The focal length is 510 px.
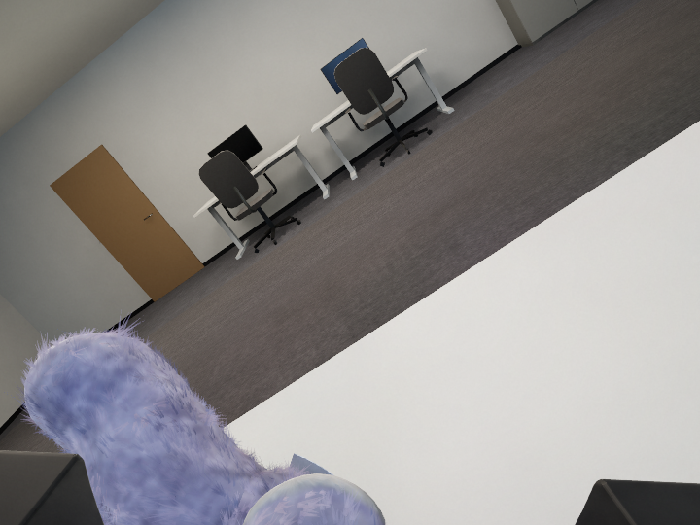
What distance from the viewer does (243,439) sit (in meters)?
0.57

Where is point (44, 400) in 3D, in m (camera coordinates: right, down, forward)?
(-0.120, 0.054, 0.198)

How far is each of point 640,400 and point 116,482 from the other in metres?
0.29

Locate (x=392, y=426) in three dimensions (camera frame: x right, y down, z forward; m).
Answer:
(0.036, 0.141, 0.436)

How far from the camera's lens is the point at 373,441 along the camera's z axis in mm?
433

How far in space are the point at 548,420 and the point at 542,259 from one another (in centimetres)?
21.1

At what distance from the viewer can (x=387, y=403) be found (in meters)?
0.47

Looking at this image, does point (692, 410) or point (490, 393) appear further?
point (490, 393)

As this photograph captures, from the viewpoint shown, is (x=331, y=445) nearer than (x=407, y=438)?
No

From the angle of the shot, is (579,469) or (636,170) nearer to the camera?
(579,469)

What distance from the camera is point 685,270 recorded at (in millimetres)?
380

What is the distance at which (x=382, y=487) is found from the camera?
382 mm

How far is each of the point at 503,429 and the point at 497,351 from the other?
0.09 meters

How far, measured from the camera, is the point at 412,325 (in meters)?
0.56

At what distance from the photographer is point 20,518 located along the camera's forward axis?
0.04 m

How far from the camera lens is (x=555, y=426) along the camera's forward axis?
335mm

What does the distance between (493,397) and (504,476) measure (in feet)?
0.24

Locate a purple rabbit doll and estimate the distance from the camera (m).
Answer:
[121, 422], 0.187 m
